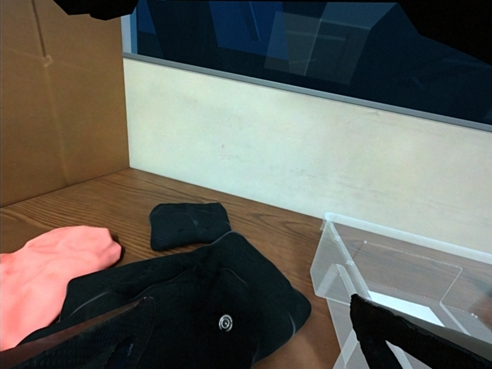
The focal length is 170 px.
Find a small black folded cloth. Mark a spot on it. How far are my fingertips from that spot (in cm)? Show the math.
Where the fingertips would meet: pixel (251, 308), depth: about 8.1 cm
Small black folded cloth: pixel (163, 221), depth: about 34.7 cm
Ahead = object depth - fingertip depth = 34.7 - 8.1 = 26.6 cm
Right of the fingertips: about -17.2 cm
Down from the fingertips: about 1.6 cm
Distance = sqrt(ahead^2 + right^2 + down^2) = sqrt(26.6^2 + (-17.2)^2 + 1.6^2) = 31.7 cm
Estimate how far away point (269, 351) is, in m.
0.21
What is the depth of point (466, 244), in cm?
55.2
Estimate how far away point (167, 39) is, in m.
0.52
